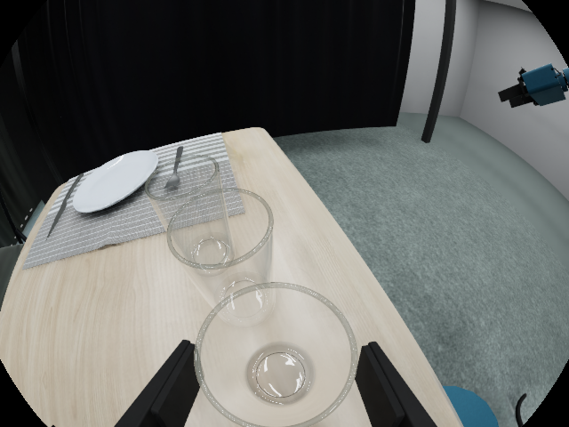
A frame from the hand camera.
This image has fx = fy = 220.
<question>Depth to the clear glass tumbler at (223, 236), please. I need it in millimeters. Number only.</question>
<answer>168</answer>
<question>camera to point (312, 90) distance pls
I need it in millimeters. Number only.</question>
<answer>1256</answer>
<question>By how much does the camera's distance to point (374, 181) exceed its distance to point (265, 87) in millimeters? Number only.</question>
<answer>223</answer>
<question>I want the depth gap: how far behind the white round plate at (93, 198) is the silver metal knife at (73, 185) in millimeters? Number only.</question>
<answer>47</answer>
